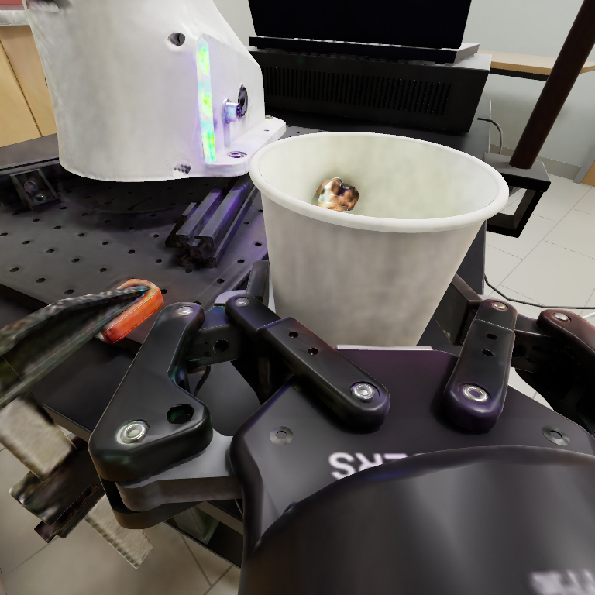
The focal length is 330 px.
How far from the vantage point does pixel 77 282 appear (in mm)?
212

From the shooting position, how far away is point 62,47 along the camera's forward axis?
20.1cm

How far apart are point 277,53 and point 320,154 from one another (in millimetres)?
599

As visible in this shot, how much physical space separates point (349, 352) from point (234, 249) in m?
0.170

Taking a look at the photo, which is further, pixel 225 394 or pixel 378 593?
pixel 225 394

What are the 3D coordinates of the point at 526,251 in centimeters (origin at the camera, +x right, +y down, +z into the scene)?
(119.5, -24.1, 172.4)

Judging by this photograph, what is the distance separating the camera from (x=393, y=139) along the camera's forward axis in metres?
0.148

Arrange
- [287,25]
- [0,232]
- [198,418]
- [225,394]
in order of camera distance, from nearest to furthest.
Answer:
1. [198,418]
2. [225,394]
3. [0,232]
4. [287,25]

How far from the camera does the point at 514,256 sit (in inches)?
66.10

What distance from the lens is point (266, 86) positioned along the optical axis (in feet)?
2.135

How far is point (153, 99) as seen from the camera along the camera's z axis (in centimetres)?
21.8

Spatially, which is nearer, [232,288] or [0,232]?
[232,288]

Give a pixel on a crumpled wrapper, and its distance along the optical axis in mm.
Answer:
(328,192), 148 mm

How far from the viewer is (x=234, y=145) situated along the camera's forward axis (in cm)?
28.9

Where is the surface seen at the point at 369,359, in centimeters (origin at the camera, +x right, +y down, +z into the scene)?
(2.1, 1.8, 9.5)

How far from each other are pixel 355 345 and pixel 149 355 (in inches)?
2.32

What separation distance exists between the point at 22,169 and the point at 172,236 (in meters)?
0.189

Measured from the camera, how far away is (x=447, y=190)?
5.50 inches
